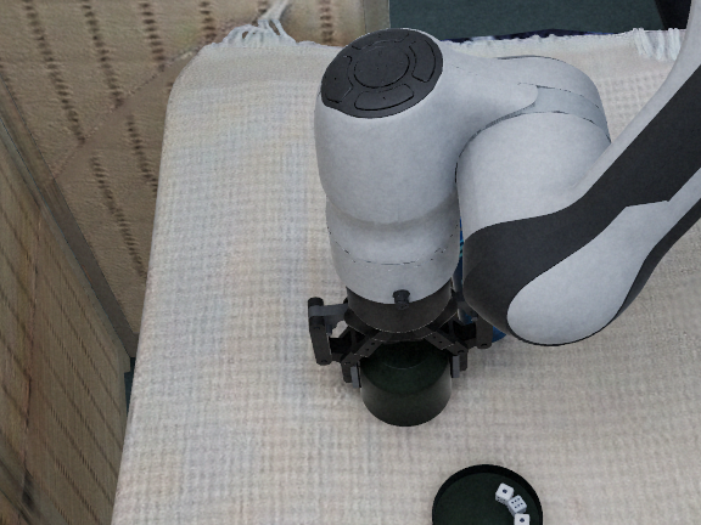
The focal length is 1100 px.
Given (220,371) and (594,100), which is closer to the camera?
(594,100)

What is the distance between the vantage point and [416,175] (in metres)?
0.629

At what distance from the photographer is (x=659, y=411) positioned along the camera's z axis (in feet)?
2.880

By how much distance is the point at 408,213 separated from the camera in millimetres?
651

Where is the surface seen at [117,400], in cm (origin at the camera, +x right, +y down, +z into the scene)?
(-35.5, 21.0, 168.3)

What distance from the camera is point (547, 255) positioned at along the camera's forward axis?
570 millimetres

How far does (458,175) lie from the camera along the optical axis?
0.655m

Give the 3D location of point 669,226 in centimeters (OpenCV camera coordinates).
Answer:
(16.5, -1.9, 56.1)

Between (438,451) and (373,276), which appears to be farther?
(438,451)

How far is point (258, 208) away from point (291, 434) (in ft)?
0.792

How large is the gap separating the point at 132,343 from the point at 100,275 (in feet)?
0.661

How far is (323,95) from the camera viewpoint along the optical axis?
2.044ft

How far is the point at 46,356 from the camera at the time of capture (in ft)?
4.316

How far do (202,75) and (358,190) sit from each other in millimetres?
552

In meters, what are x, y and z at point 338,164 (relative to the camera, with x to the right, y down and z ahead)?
(-0.007, -0.056, 0.631)

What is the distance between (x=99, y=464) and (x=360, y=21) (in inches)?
27.26

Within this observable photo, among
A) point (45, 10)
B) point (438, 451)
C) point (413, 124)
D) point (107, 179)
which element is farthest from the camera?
point (107, 179)

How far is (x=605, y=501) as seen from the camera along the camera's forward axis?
0.836 m

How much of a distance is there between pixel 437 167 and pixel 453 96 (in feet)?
0.148

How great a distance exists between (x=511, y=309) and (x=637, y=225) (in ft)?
0.270

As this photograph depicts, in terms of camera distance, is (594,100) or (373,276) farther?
(373,276)

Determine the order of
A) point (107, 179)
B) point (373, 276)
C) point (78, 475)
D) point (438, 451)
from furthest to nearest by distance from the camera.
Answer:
point (107, 179), point (78, 475), point (438, 451), point (373, 276)

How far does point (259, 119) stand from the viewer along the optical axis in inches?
43.38
